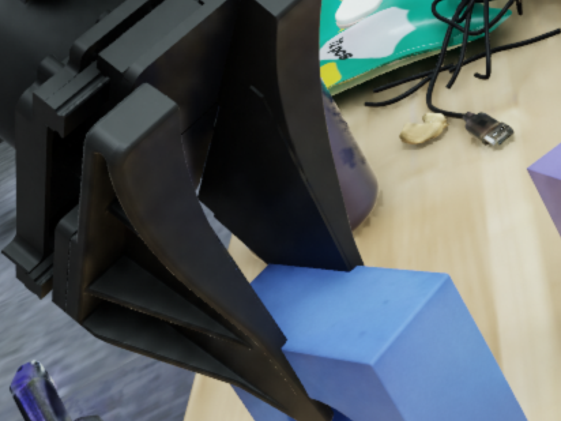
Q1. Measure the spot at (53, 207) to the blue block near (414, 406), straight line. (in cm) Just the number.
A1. 11.8

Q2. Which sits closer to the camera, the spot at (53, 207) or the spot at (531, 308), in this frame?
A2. spot at (53, 207)

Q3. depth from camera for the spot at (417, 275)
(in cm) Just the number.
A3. 31.7

